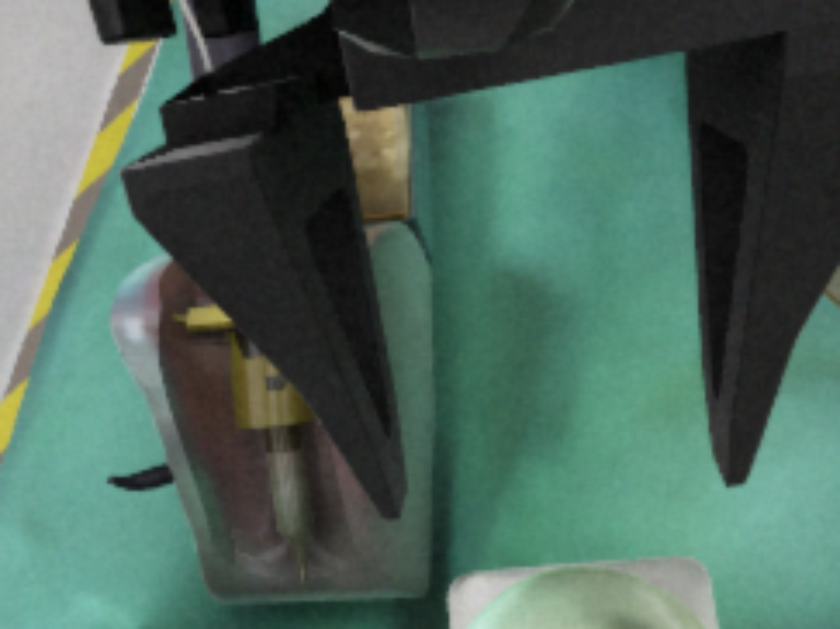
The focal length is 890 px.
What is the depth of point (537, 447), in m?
0.285
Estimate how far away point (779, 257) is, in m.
0.122
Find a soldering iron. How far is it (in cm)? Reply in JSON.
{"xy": [285, 489], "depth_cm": 25.1}
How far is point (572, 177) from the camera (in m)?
0.310
